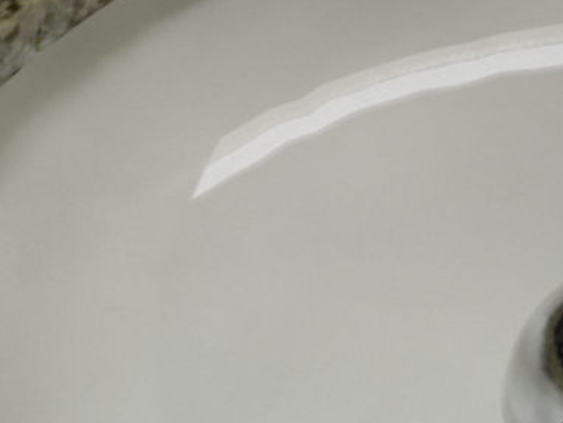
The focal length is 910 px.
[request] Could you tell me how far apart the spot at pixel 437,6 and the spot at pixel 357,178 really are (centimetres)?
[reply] 8.5
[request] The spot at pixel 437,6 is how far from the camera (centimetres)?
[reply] 41.3
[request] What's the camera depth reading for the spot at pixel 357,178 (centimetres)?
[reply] 40.6
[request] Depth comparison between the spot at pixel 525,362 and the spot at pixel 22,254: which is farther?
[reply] spot at pixel 22,254
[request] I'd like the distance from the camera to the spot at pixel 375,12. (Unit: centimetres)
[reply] 41.6
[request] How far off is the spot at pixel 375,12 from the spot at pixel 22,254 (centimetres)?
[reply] 18.8
